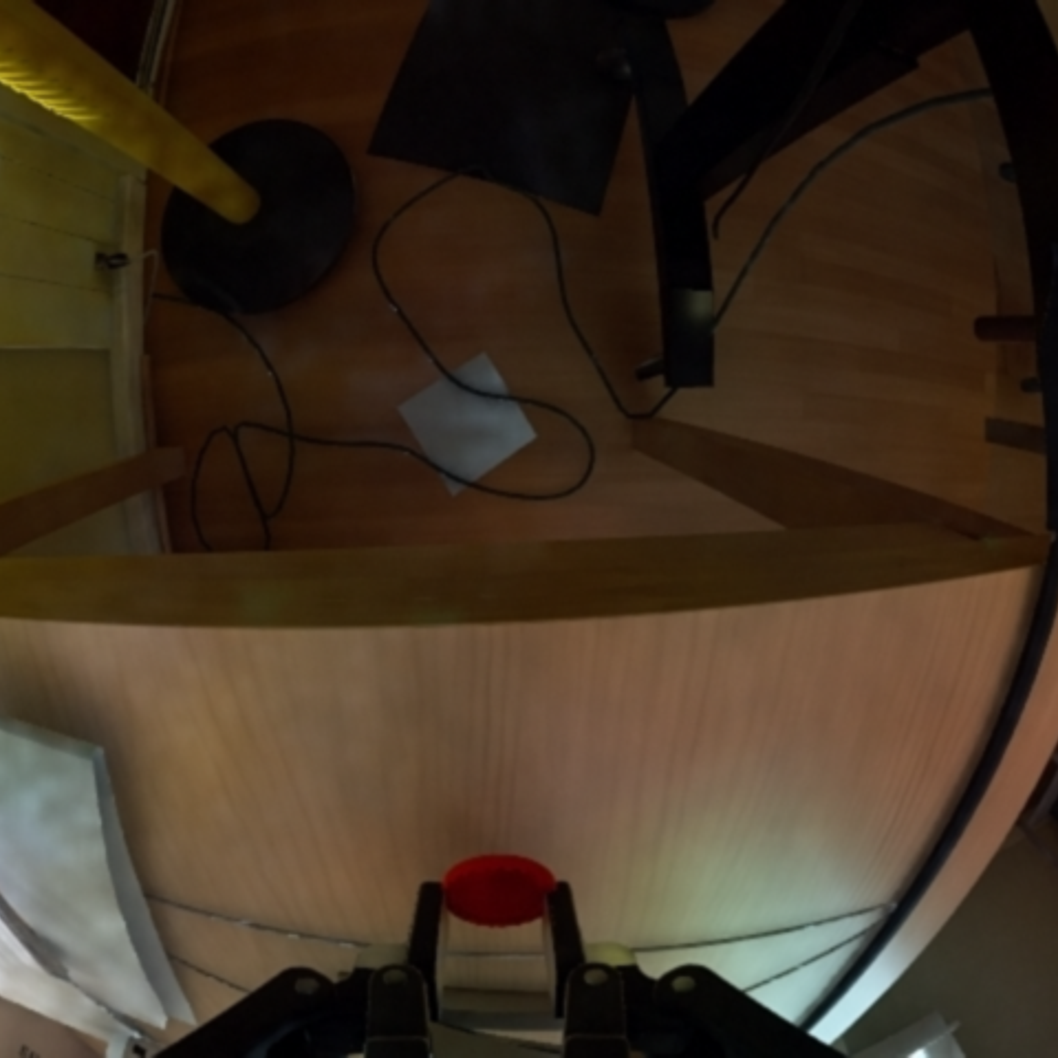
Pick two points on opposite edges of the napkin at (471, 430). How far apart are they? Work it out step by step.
Real span ≈ 16.5 cm
Opposite edges: (438, 380), (495, 465)
Apparent span = √((495 - 438)² + (465 - 380)²) = 102 px
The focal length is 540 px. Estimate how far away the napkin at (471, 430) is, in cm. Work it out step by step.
Depth = focal length · real span / apparent span = 540 · 16.5 / 102 = 87.4 cm
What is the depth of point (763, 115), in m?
0.343
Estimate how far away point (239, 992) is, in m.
0.180
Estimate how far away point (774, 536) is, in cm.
22.5
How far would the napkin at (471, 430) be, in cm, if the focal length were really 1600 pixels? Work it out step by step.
Depth = focal length · real span / apparent span = 1600 · 16.5 / 102 = 258.8 cm
